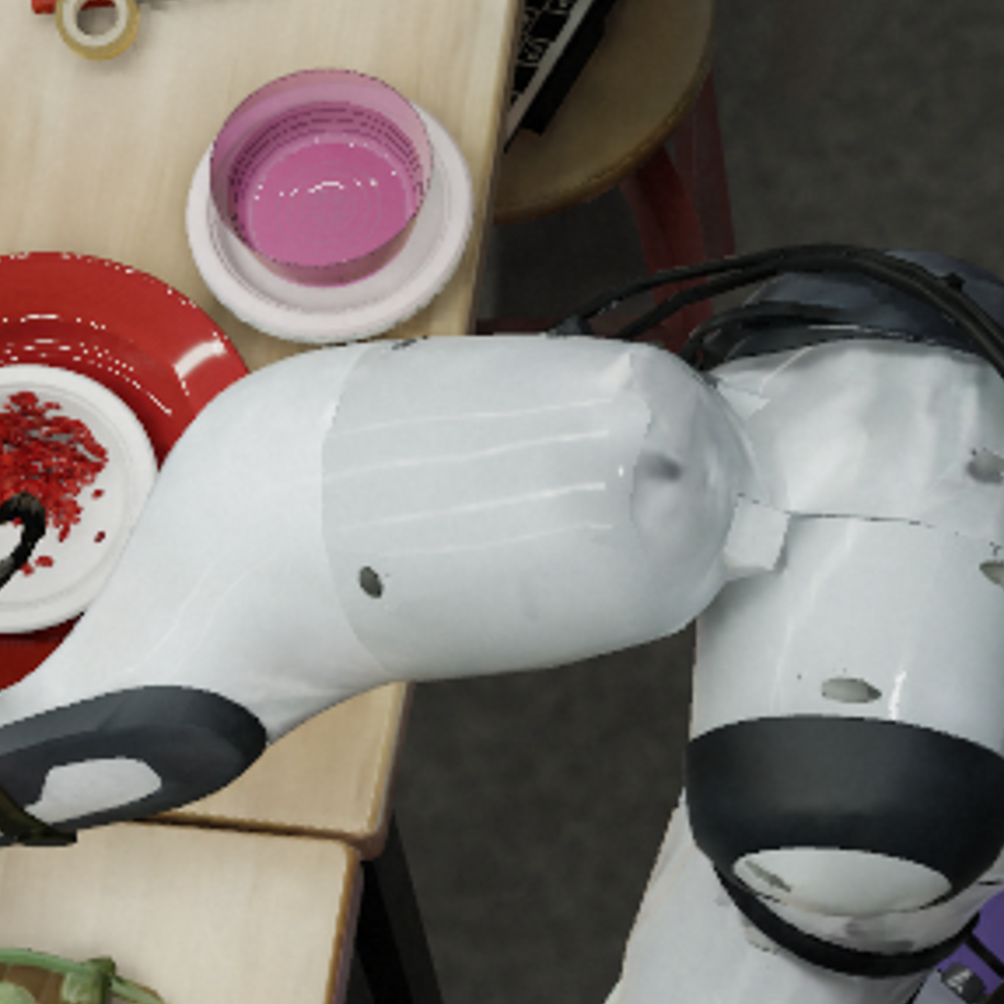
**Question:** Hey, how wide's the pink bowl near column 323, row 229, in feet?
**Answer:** The pink bowl near column 323, row 229 has a width of 0.4 ft.

